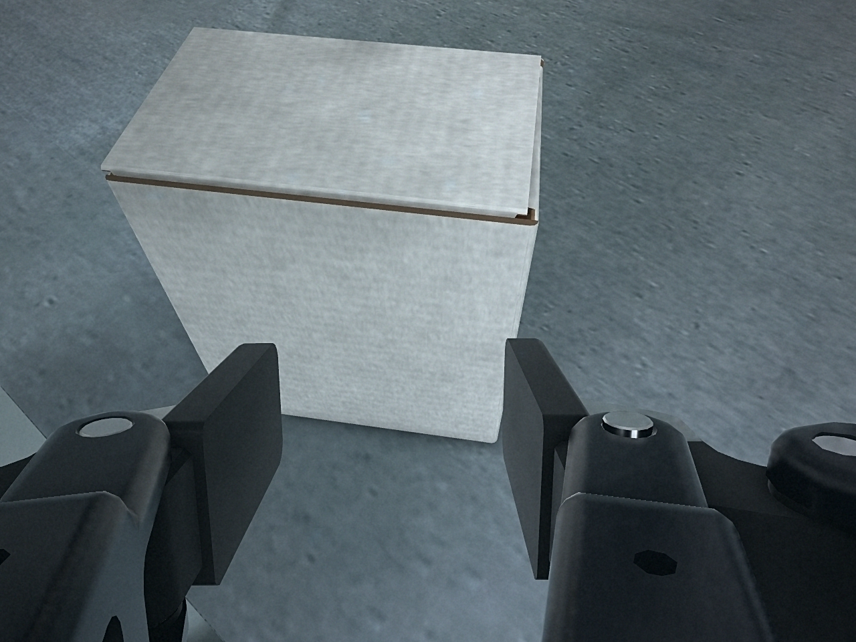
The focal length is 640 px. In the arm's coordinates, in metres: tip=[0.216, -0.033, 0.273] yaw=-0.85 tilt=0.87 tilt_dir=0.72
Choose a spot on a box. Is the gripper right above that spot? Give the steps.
Box: at (424, 162)
Going straight down, the gripper lands at: (413, 619)
Error right in the image ≈ 0.005 m
Error up in the image ≈ 0.102 m
Image right, in the arm's axes = (cos(yaw), sin(yaw)) = (cos(-0.85), sin(-0.85)) = (0.660, -0.751)
Image up, in the arm's axes = (-sin(yaw), cos(yaw)) = (0.751, 0.660)
Move = error right × image right + error up × image up = 0.005 × (0.660, -0.751) + 0.102 × (0.751, 0.660) = (0.080, 0.064) m
Goal = tip + move = (0.216, -0.033) + (0.080, 0.064) = (0.296, 0.031) m
Length of the move = √(0.080² + 0.064²) = 0.102 m
Lined up (within 0.02 m)? 0.102 ≥ 0.02, so no
